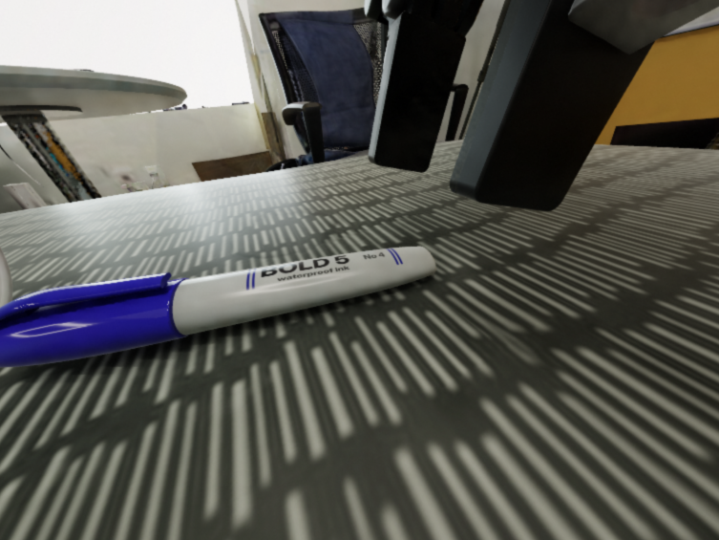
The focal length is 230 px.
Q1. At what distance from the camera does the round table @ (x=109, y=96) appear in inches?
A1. 16.3

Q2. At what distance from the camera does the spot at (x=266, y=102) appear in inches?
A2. 50.6

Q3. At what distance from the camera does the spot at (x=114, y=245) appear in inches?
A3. 5.6

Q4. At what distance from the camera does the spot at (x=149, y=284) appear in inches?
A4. 2.5

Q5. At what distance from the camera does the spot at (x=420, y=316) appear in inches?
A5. 2.9

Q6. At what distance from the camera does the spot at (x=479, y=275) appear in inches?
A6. 3.4

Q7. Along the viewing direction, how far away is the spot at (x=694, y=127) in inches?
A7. 42.4

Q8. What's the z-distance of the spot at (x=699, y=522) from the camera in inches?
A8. 1.4

